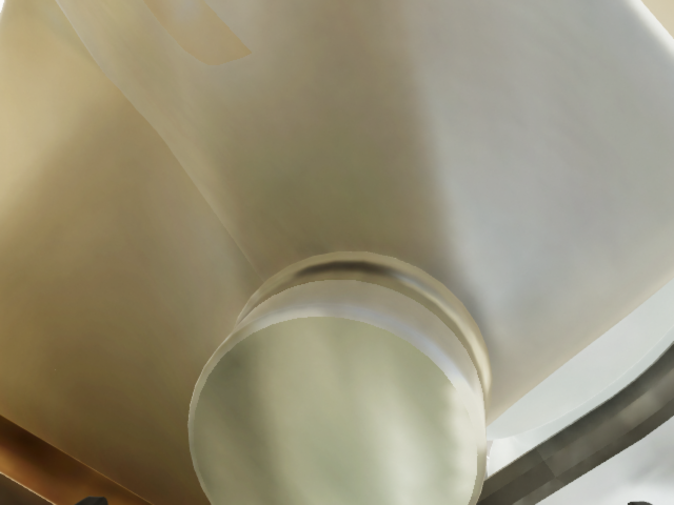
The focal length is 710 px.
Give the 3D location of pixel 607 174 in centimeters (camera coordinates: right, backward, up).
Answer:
(4.8, -12.5, 1.4)

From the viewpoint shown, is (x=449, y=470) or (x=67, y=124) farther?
(x=67, y=124)

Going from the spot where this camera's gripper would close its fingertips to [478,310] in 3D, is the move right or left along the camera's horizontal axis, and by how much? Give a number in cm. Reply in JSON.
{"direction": "right", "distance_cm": 2.3}

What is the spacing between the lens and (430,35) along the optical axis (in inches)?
4.93

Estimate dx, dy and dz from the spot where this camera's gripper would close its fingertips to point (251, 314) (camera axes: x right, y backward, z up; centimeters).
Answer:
(-1.8, -1.3, 3.2)

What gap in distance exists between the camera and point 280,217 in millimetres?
135

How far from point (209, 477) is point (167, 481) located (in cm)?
3.7

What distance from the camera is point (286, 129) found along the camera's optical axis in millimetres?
132

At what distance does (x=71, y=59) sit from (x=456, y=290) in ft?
0.284

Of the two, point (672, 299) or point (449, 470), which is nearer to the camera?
point (449, 470)

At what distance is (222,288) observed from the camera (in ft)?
0.464

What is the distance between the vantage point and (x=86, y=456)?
0.152 meters

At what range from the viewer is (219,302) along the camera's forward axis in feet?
0.466

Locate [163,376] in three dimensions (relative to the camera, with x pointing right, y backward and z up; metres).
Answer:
(-0.036, -0.146, -0.026)

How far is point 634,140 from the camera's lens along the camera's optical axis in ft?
0.408

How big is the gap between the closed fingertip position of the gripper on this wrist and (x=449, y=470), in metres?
0.017

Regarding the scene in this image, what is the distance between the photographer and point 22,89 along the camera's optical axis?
0.461ft

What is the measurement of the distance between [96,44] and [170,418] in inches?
3.00

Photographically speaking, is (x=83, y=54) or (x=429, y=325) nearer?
(x=429, y=325)

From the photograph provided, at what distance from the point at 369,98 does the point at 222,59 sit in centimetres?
2.9

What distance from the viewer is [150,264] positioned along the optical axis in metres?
0.142

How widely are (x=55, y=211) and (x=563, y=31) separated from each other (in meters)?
0.102

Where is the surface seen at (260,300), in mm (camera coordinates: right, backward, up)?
(-14, -128, -9)
